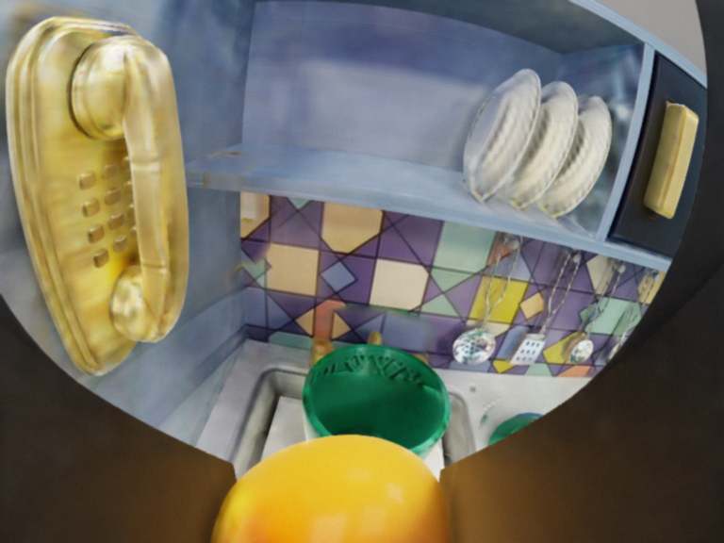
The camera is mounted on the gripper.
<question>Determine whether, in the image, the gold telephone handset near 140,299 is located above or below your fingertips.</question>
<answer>above</answer>
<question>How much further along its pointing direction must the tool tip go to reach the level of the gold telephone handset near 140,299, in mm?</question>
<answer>37 millimetres</answer>
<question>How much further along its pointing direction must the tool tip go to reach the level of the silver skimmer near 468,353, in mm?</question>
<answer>252 millimetres</answer>
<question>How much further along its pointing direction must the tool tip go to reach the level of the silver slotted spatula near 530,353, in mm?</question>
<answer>245 millimetres</answer>
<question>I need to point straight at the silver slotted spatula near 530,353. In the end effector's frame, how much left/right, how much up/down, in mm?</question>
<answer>193 millimetres right and 39 millimetres down</answer>
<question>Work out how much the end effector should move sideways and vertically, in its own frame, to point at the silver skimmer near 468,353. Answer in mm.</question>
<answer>120 millimetres right and 36 millimetres down</answer>
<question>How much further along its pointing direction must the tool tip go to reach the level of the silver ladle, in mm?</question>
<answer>249 millimetres</answer>
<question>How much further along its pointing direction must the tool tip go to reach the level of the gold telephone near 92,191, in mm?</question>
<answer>17 millimetres</answer>
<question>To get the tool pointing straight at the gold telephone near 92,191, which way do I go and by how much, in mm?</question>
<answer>92 millimetres left and 88 millimetres up</answer>
